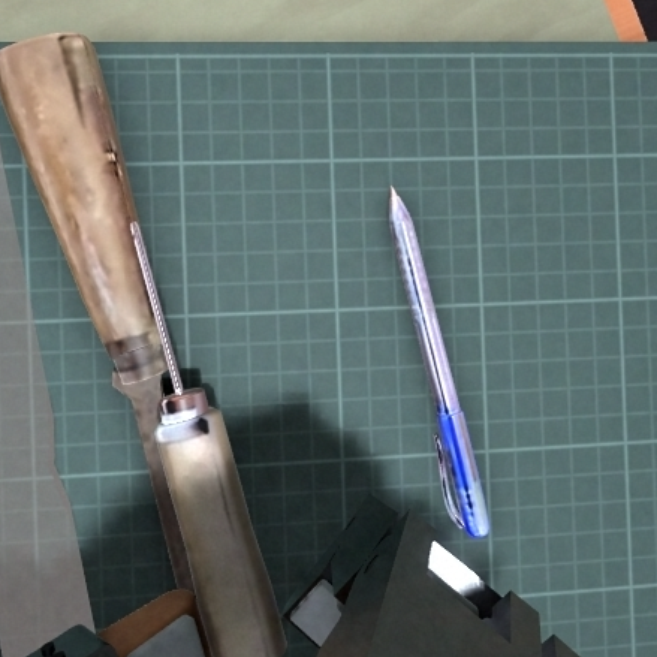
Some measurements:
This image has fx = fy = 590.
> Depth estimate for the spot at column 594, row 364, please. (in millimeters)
268
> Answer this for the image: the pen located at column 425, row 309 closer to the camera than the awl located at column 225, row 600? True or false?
false
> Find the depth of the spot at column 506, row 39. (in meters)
0.256
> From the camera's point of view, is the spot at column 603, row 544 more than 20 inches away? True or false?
false
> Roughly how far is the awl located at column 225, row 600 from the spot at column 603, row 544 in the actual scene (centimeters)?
17.1
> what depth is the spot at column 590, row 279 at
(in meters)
0.265
